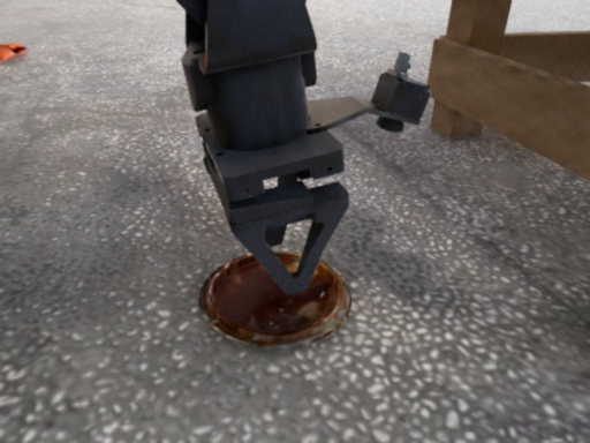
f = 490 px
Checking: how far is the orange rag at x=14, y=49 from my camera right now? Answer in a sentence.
The distance between the lens and the orange rag at x=14, y=49 is 93.8 cm.
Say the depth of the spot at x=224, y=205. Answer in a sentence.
The spot at x=224, y=205 sits 27.0 cm from the camera.
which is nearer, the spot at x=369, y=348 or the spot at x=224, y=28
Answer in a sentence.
Comparing how far the spot at x=369, y=348 and the spot at x=224, y=28 are from the camera, the nearer is the spot at x=224, y=28.
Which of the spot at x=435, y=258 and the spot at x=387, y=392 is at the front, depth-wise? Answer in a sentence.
Checking the spot at x=435, y=258 against the spot at x=387, y=392, the one with less depth is the spot at x=387, y=392.
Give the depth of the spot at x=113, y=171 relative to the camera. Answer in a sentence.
Along the camera's viewing axis, the spot at x=113, y=171 is 52.5 cm out.
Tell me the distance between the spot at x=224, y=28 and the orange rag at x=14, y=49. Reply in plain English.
Straight-line distance, the spot at x=224, y=28 to the orange rag at x=14, y=49: 90.8 cm.
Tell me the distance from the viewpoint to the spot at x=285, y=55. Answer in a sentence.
From the lens, the spot at x=285, y=55 is about 23.9 cm away.
